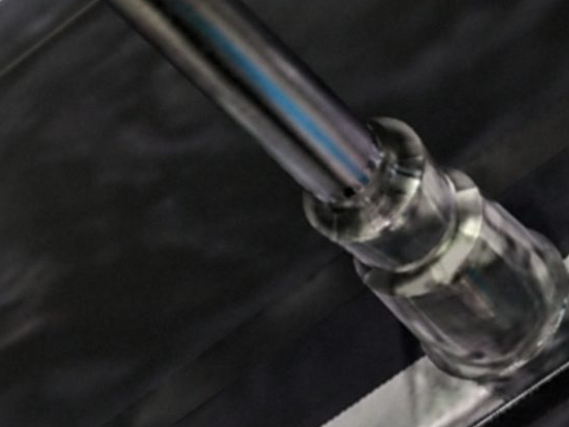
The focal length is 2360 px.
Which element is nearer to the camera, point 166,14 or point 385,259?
point 166,14

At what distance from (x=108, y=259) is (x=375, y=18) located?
0.082 meters

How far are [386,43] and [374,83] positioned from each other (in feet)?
0.035

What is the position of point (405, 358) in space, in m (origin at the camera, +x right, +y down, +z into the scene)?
(0.025, 0.030, 0.496)

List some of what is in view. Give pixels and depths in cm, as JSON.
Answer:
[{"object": "faucet spout", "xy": [190, 24], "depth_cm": 40.2}]

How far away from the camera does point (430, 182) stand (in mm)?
449

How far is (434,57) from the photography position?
0.518m

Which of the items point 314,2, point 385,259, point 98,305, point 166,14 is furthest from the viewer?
point 98,305

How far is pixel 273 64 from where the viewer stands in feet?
1.369

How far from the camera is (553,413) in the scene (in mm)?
481

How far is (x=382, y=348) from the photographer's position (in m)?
0.501

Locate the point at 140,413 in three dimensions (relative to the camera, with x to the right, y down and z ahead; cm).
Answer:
(-3.4, 4.7, 56.0)

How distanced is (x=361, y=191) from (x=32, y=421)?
0.479 ft

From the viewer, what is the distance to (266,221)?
0.536 meters

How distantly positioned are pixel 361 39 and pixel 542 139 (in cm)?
5.4

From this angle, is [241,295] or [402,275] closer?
[402,275]

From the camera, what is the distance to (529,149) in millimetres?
535

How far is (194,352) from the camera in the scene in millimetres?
558
